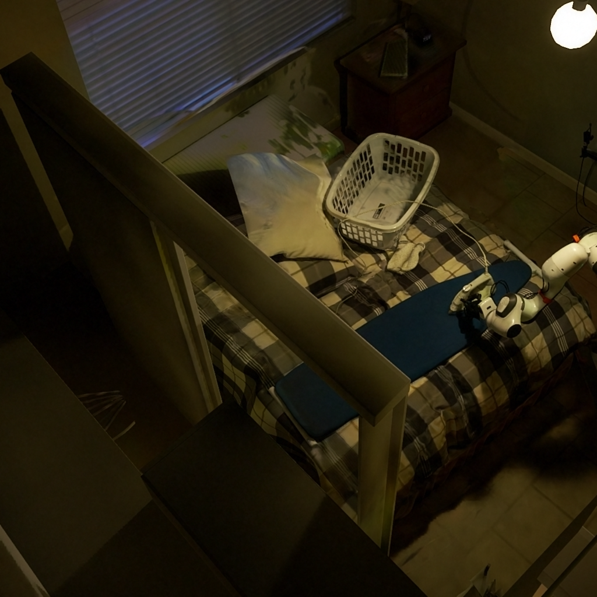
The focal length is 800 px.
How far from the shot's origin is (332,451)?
10.775 ft

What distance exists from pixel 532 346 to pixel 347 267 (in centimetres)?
91.5

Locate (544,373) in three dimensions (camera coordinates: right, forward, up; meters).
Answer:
(1.139, 3.679, -0.346)

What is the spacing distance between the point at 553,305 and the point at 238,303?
4.764 feet

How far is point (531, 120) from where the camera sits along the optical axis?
487.9 centimetres

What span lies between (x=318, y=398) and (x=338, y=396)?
0.278 ft

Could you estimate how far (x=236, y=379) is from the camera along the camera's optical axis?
12.050 feet

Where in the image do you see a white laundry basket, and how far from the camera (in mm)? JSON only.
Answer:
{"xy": [376, 235], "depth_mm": 3778}

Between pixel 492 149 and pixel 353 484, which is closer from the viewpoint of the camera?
pixel 353 484

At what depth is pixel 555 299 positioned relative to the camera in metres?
3.666

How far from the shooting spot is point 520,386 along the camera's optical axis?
11.994 ft

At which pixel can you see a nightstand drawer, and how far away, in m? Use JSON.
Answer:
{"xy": [401, 125], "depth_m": 4.995}

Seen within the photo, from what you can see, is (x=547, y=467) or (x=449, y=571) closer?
(x=449, y=571)

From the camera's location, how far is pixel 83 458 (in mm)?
2205

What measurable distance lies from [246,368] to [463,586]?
140.5cm

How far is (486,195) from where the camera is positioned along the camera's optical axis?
195.27 inches

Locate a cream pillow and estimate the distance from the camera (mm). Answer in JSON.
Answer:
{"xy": [270, 207], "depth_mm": 3664}

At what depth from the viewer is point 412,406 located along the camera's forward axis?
3.370m

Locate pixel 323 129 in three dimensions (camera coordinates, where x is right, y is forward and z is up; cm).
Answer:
(14.1, 443.2, 94.0)

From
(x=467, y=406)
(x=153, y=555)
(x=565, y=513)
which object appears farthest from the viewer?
(x=565, y=513)
